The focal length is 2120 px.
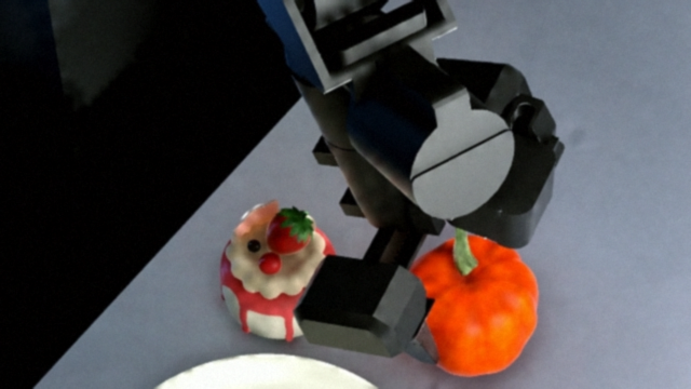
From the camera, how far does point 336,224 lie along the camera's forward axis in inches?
49.81

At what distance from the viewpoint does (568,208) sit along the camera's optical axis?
50.08 inches

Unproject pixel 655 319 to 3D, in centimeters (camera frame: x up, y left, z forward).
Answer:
(-7.2, -17.9, 122.5)

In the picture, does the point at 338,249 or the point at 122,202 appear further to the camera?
the point at 122,202

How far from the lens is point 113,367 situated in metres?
1.206

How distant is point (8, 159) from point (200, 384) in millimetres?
482

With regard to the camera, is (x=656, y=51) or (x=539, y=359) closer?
(x=539, y=359)

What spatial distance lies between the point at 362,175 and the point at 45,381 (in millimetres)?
243

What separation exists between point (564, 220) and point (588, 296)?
0.055 m

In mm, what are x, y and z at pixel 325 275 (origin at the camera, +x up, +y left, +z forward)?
(-42, 10, 1096)

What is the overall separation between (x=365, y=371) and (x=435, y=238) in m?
0.101

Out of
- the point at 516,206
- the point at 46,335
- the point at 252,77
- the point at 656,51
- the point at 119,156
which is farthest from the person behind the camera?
the point at 252,77

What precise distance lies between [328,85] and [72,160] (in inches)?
22.73

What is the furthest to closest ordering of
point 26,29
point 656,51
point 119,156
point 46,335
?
point 46,335 > point 119,156 > point 26,29 > point 656,51

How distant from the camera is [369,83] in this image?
3.317ft

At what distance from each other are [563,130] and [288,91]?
100.4 centimetres

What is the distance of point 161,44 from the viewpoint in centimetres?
157.4

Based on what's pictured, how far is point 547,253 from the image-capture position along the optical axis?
125.3 centimetres

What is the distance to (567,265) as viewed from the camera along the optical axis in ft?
4.093

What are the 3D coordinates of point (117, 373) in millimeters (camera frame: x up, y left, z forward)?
(-101, 130, 1204)

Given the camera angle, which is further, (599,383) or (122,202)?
(122,202)

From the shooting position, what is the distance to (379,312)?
3.502ft

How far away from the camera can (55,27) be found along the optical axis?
56.11 inches
